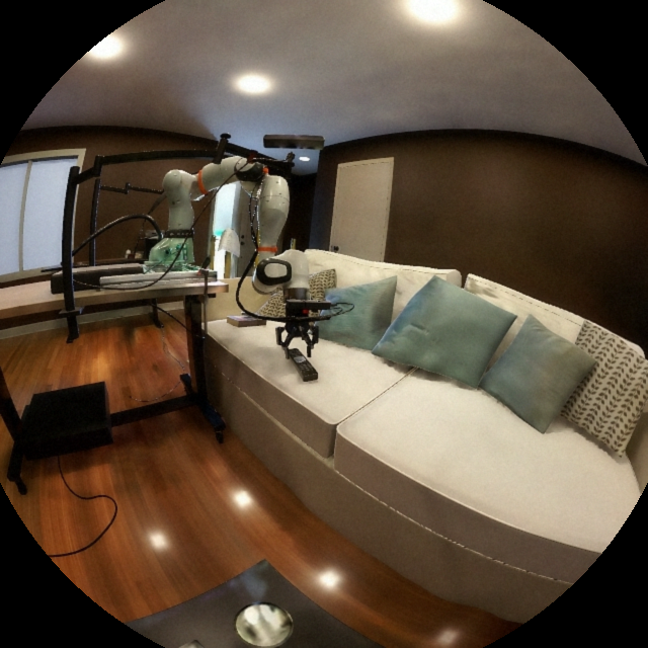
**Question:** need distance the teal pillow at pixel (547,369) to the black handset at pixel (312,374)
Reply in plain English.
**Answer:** approx 75.3 centimetres

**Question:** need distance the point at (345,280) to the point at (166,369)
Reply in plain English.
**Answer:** approx 139.4 centimetres

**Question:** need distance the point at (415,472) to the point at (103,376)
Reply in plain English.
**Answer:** approx 192.2 centimetres

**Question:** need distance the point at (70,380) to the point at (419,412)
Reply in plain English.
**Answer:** approx 209.5 centimetres

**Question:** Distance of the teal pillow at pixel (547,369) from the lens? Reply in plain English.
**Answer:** Looks like 54.6 centimetres.

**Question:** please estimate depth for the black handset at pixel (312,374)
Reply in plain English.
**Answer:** The depth is 72.2 centimetres.

